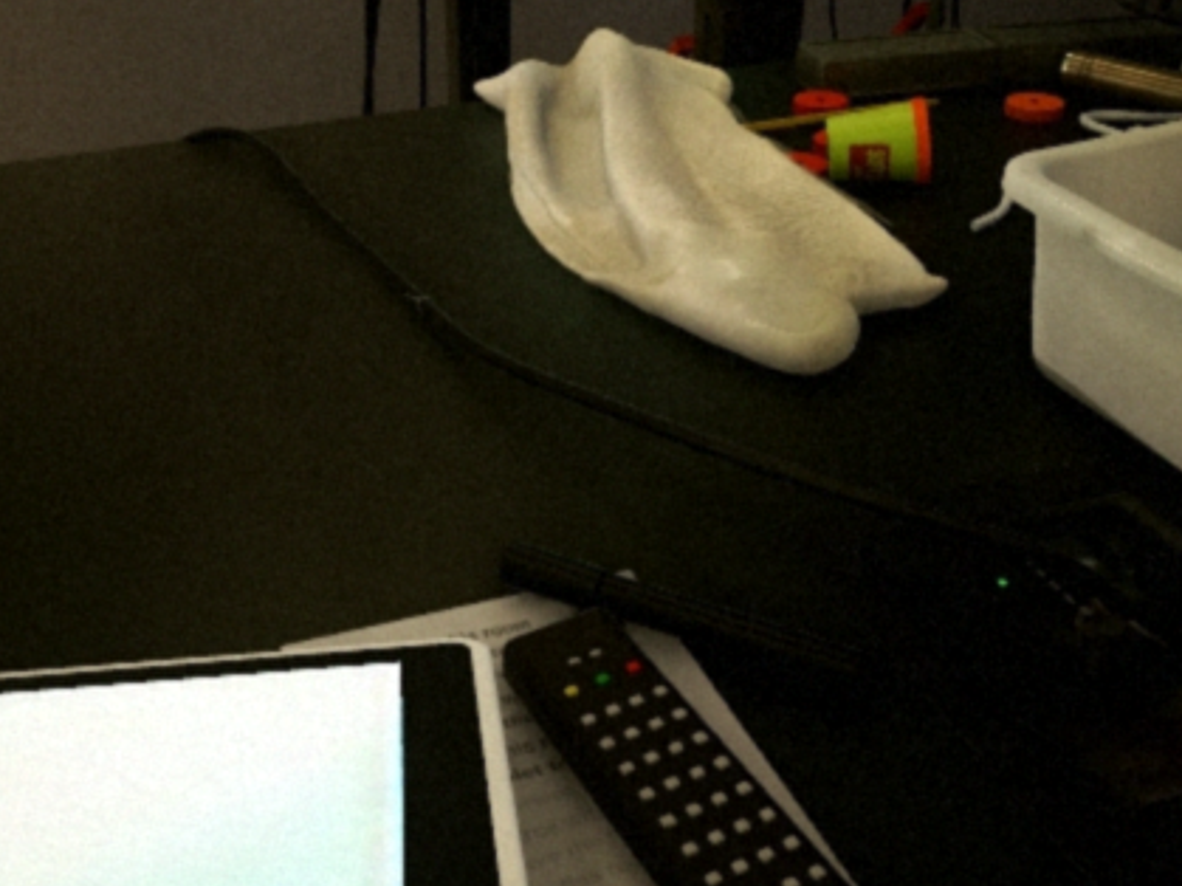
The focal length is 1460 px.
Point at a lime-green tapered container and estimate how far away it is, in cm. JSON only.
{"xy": [881, 156], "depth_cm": 84.4}
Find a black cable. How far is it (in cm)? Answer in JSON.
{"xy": [1022, 543], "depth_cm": 48.1}
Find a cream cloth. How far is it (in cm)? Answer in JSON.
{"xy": [627, 125], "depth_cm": 84.3}
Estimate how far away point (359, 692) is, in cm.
43.1
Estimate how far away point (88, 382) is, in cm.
69.8
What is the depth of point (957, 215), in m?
0.820
